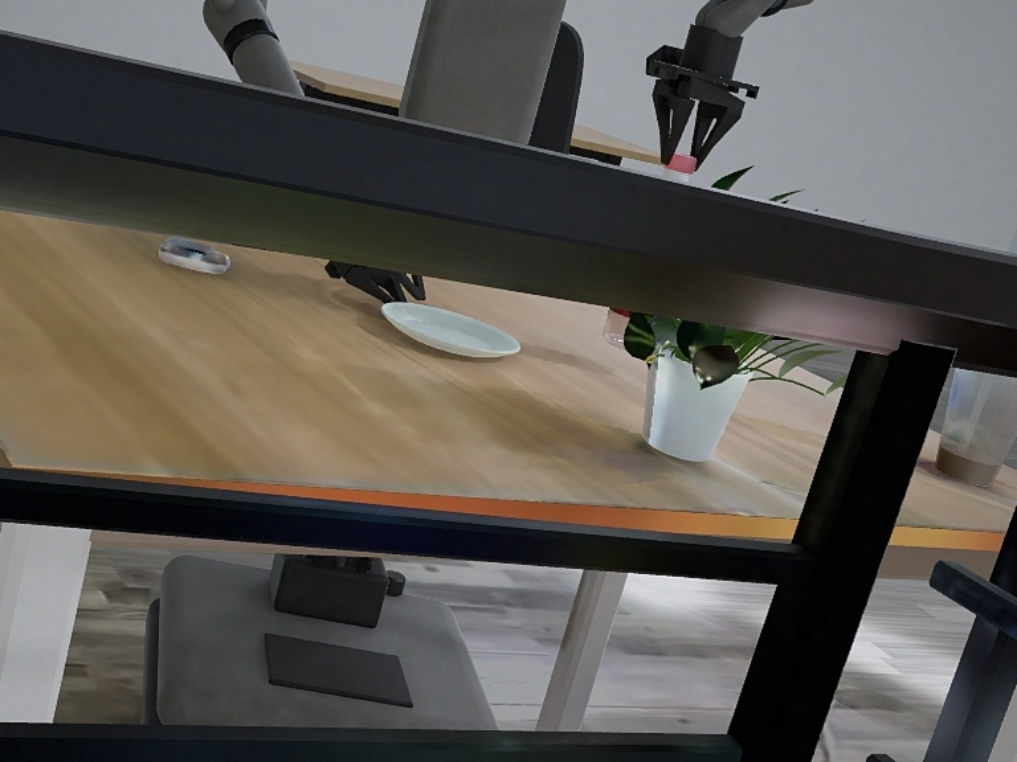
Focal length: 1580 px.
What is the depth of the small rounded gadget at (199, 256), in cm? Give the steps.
Real span ≈ 7.7 cm
Edges: (160, 247), (230, 264)
Span in pixels = √((230 − 160)² + (264 − 247)²) = 72 px
Distance from the camera = focal length × real span / span in pixels = 1580 × 7.7 / 72 = 169.0 cm
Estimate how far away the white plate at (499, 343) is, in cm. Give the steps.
Real span ≈ 14.7 cm
Edges: (381, 312), (517, 351)
Span in pixels = √((517 − 381)² + (351 − 312)²) = 141 px
Distance from the camera = focal length × real span / span in pixels = 1580 × 14.7 / 141 = 164.7 cm
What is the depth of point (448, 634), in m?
2.40
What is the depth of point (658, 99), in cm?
167.3
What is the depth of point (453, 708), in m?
2.16
